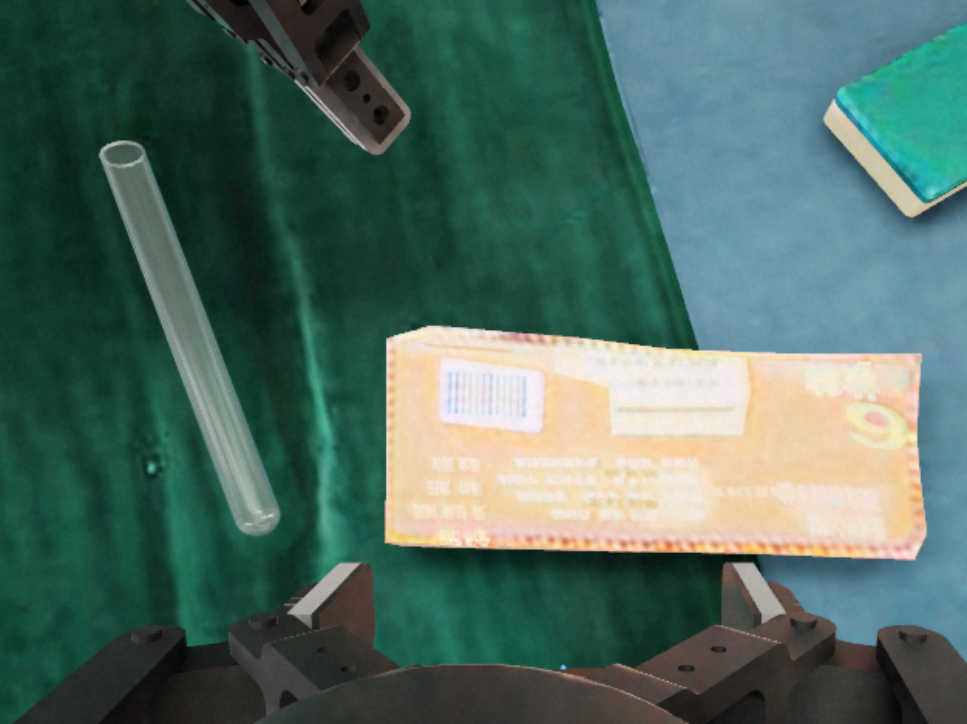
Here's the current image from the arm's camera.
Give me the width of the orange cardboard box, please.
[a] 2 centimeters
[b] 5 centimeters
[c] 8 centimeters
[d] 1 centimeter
[c]
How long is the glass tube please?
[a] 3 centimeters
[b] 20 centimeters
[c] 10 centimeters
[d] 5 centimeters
[b]
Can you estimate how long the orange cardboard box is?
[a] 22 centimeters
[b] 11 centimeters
[a]
